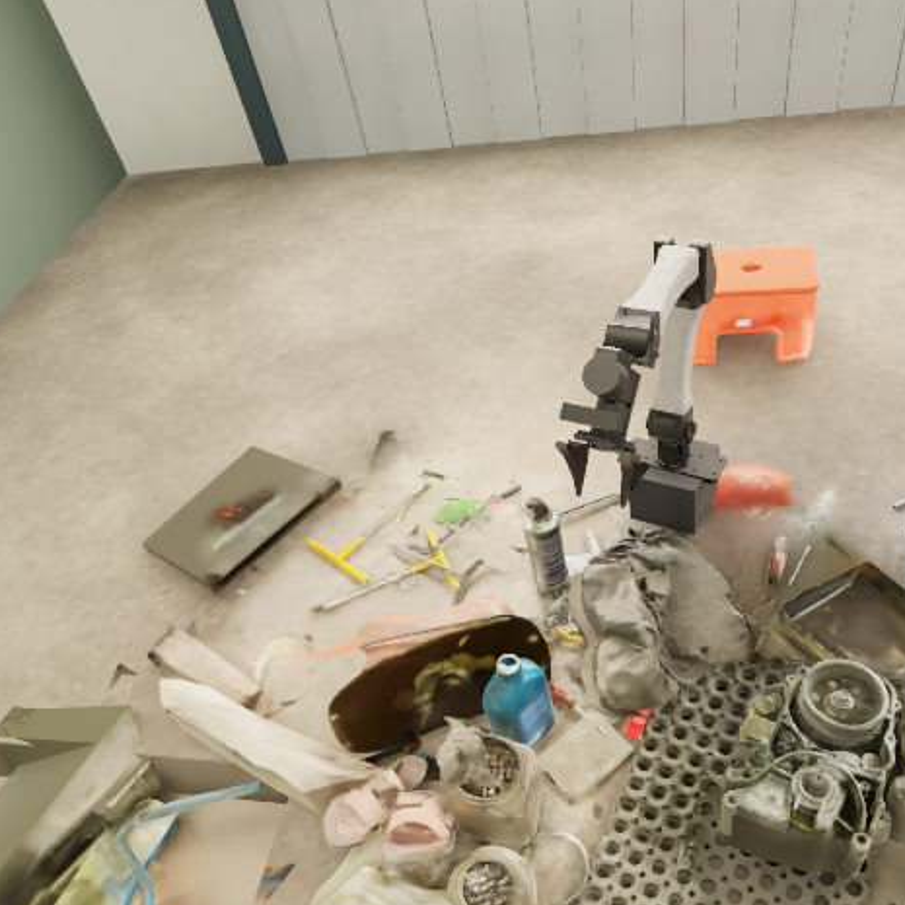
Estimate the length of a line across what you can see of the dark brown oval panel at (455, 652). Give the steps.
True size ≈ 36.3 cm
Edges: (329, 717), (525, 617)
Size in the image = √((525 - 329)² + (717 - 617)²) = 220 px
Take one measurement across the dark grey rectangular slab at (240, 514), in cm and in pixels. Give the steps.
True size ≈ 37.7 cm
Edges: (177, 569), (299, 464)
Size in the image = √((299 - 177)² + (569 - 464)²) = 161 px
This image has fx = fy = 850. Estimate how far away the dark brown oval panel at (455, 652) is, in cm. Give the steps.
Depth = focal length · true size / size in the image = 850 · 36.3 / 220 = 140.2 cm
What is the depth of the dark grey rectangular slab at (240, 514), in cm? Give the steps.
Depth = focal length · true size / size in the image = 850 · 37.7 / 161 = 199.0 cm
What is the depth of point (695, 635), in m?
1.494
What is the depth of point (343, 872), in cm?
127.3
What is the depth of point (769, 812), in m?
1.102
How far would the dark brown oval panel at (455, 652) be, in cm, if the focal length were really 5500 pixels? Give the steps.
Depth = focal length · true size / size in the image = 5500 · 36.3 / 220 = 907.5 cm
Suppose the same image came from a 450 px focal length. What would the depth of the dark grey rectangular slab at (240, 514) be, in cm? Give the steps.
Depth = focal length · true size / size in the image = 450 · 37.7 / 161 = 105.4 cm
